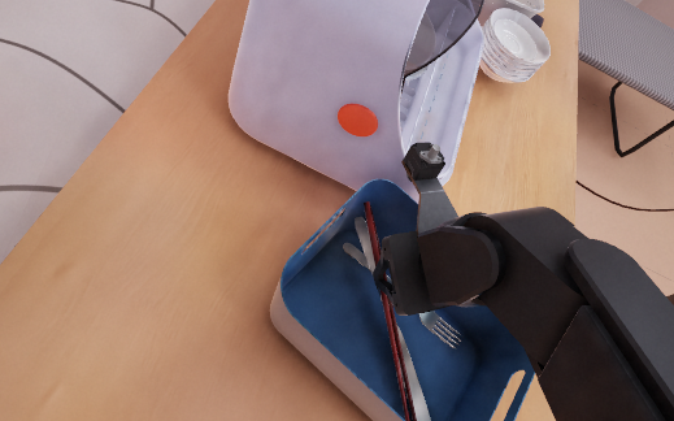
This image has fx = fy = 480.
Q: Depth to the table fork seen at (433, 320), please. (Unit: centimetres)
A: 54.8
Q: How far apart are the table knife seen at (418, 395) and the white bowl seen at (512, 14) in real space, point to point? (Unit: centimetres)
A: 61.2
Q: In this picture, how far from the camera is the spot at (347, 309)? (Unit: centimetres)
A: 52.1
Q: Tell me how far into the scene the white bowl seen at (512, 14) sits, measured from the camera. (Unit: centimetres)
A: 76.8
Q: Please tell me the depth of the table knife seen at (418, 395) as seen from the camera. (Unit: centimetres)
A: 49.2
